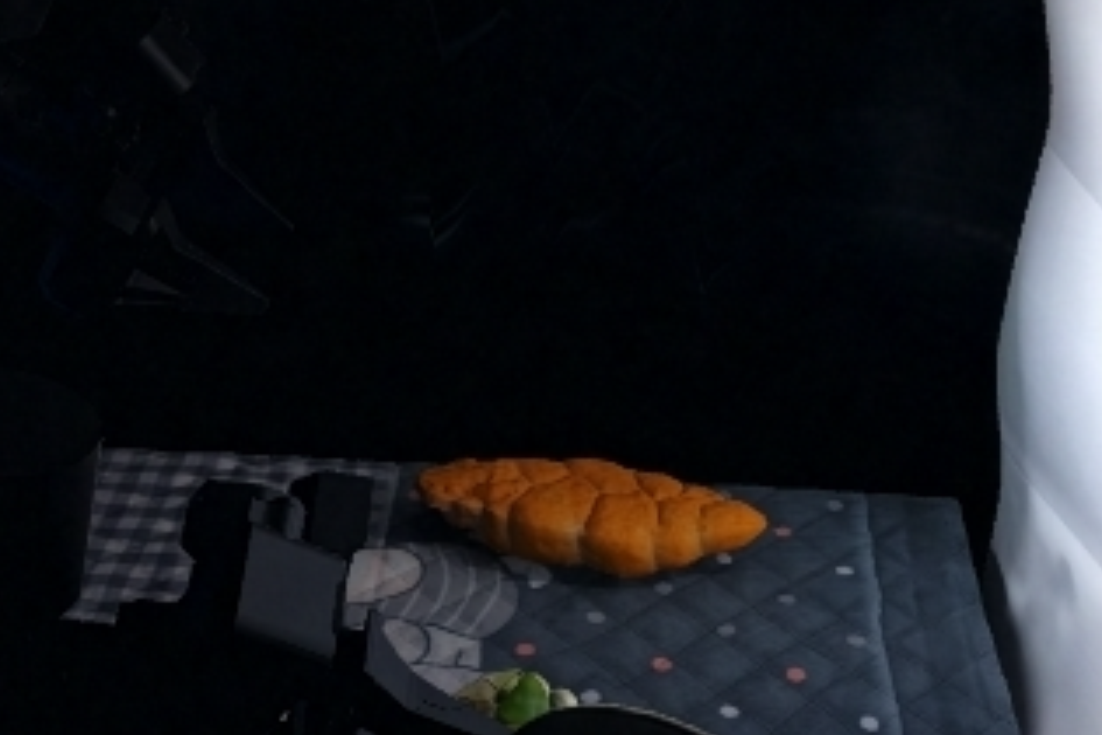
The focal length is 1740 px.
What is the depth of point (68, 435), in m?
0.49
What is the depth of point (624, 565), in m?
0.91
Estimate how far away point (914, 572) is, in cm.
96.7
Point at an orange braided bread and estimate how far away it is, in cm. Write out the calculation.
Position in the image: (638, 544)
Opposite edges: (413, 486), (751, 540)
Size in pixels = sqrt((751 - 413)^2 + (540 - 486)^2) = 342 px
Physical size: about 18.3 cm
Distance = focal length * physical size / size in pixels = 1740 * 18.3 / 342 = 93.1 cm
